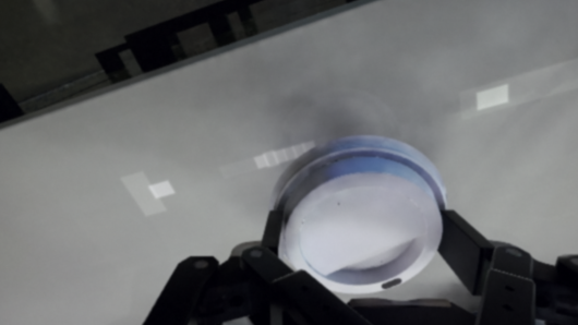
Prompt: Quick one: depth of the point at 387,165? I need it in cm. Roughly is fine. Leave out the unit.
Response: 14

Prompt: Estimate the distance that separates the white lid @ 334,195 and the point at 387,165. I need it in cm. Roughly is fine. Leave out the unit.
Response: 3

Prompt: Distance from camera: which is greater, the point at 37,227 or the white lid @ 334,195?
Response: point at 37,227

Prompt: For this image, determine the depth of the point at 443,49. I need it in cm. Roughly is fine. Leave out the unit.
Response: 16

